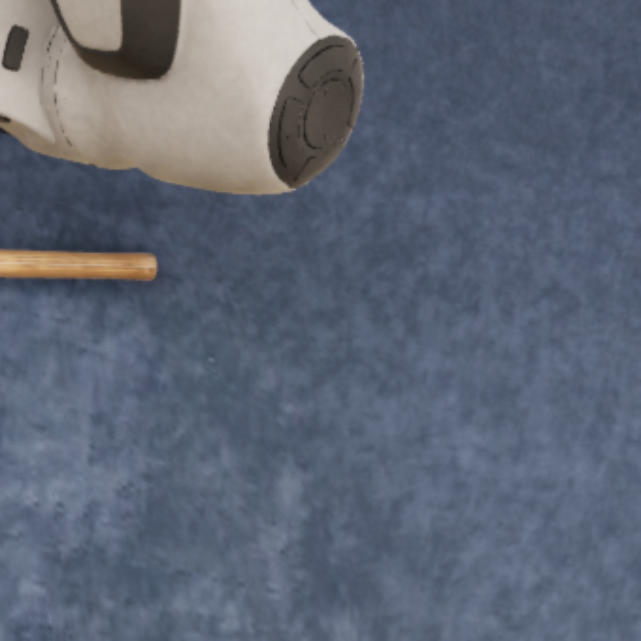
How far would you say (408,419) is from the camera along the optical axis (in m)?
1.07

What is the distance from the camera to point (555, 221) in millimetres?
1092

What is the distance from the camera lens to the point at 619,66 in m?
1.09

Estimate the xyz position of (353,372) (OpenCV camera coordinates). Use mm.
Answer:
(25, 40, 1049)

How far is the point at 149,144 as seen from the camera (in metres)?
0.58

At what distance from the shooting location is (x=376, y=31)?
1.02 m

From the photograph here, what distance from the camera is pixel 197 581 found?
102.6cm

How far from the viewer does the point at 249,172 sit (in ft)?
1.83

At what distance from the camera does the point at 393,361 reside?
1.06 metres

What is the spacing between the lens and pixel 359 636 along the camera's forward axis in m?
1.08

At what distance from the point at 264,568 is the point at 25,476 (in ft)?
0.67

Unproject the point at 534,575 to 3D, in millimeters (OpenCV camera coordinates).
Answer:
(173, 207, 1121)

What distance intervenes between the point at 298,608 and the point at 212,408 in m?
0.18

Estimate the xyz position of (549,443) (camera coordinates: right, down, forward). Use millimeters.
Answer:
(186, 99, 1112)
